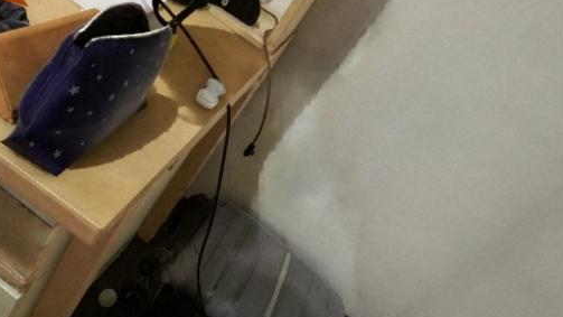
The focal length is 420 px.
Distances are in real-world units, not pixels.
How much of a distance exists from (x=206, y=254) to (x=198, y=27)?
622mm

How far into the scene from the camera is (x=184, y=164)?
3.751 ft

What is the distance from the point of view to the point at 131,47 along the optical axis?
35.8 centimetres

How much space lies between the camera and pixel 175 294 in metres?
1.083

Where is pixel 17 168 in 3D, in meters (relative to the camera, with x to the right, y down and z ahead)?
(-0.229, 0.007, 0.357)

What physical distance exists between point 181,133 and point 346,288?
1042 millimetres

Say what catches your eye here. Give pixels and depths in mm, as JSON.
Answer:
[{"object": "dark blue pouch", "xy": [59, 129], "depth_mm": 346}]

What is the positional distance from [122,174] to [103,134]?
0.044 m

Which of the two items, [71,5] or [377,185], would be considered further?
[377,185]

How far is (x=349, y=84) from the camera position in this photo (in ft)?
3.552

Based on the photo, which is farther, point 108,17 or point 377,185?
point 377,185

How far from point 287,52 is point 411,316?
858 millimetres

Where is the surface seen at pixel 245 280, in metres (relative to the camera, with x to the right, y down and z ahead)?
(-0.101, 0.308, 1.145)

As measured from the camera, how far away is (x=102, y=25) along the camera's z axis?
379mm

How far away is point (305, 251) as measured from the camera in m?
1.379

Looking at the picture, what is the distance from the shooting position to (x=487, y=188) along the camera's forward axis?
1.132m

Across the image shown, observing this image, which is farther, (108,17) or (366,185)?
(366,185)

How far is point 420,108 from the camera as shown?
1070mm
